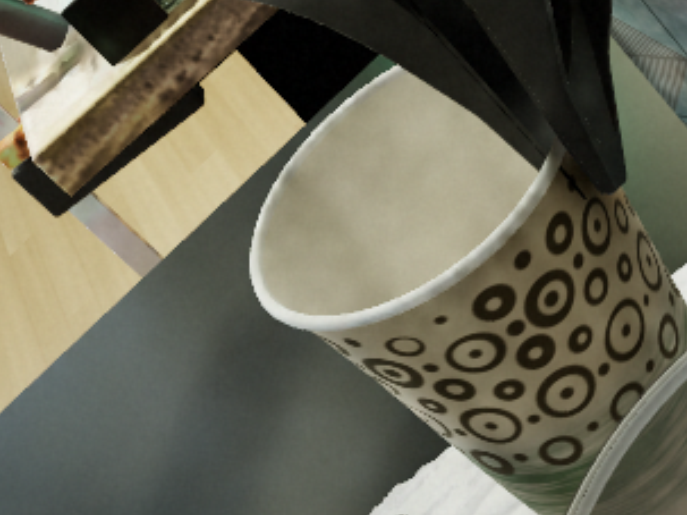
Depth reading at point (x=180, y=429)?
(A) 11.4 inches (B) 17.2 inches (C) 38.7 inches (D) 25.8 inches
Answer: (D) 25.8 inches
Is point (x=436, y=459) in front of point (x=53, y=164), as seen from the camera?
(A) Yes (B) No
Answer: (A) Yes
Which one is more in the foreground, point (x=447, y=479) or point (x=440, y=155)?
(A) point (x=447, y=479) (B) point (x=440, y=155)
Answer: (B) point (x=440, y=155)
